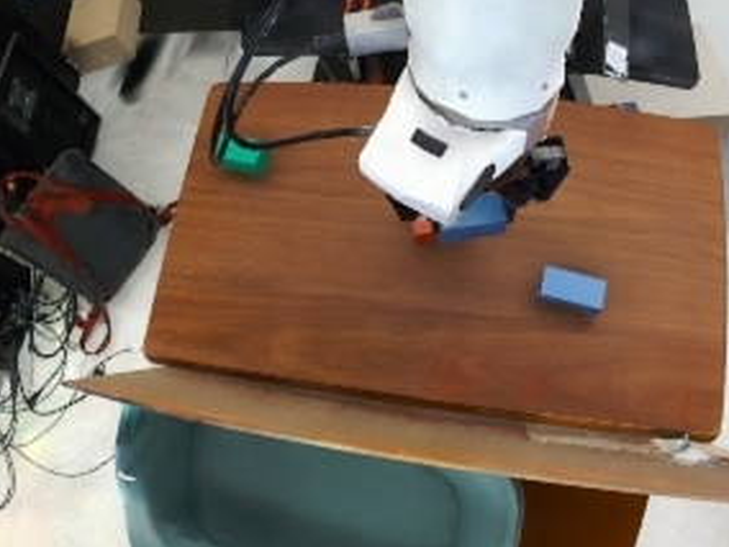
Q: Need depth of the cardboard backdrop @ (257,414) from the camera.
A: approx. 46.4 centimetres
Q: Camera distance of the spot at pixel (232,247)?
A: approx. 63.4 centimetres
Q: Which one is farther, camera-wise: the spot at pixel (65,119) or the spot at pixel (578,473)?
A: the spot at pixel (65,119)
